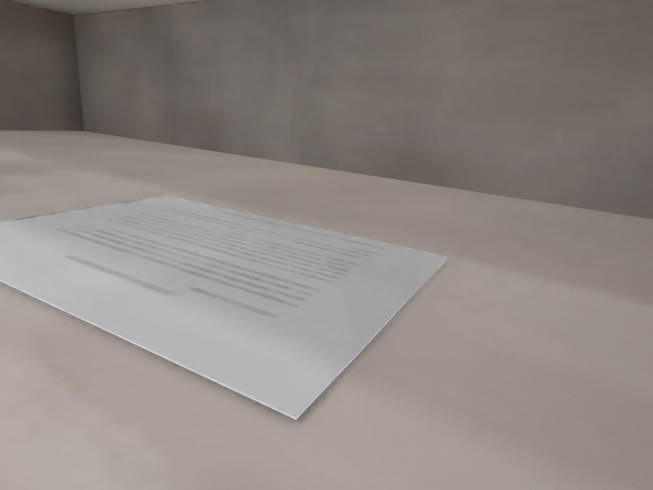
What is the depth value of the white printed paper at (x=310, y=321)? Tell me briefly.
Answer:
The depth is 14.1cm.
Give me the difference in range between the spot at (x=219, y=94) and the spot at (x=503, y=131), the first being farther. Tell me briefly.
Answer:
Something like 20.0cm.
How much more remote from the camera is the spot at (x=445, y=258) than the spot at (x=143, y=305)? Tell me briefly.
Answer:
Depth difference is 7.7cm.
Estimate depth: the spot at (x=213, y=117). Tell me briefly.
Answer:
I'd estimate 65.2cm.
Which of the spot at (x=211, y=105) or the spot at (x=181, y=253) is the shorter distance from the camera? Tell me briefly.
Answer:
The spot at (x=181, y=253) is nearer the lens.
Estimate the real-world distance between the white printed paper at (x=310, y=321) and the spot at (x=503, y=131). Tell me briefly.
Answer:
About 37.6cm apart.
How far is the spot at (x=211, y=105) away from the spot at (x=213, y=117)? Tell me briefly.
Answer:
It's about 1.8cm.
